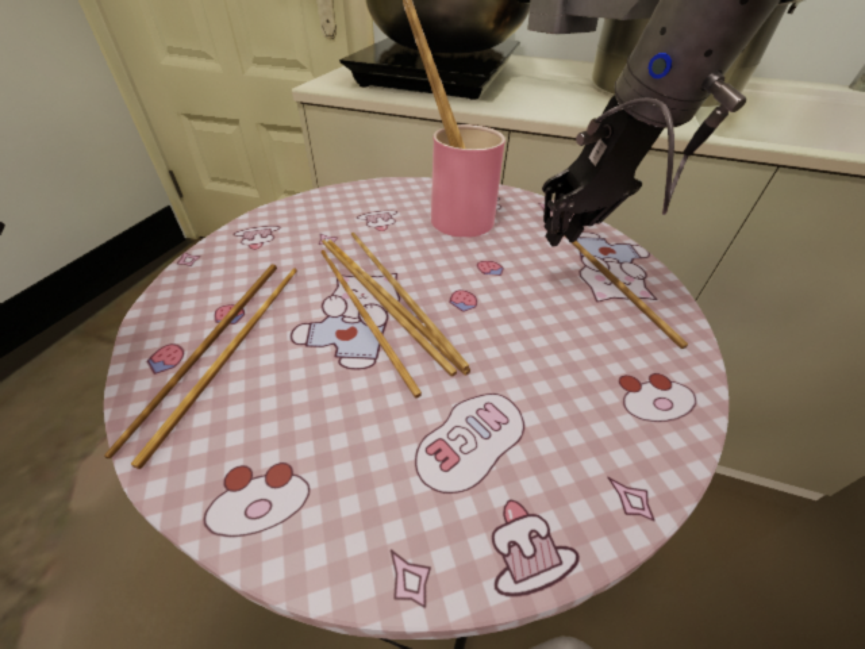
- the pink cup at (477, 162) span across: 8.1cm.
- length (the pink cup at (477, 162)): 13.8cm.
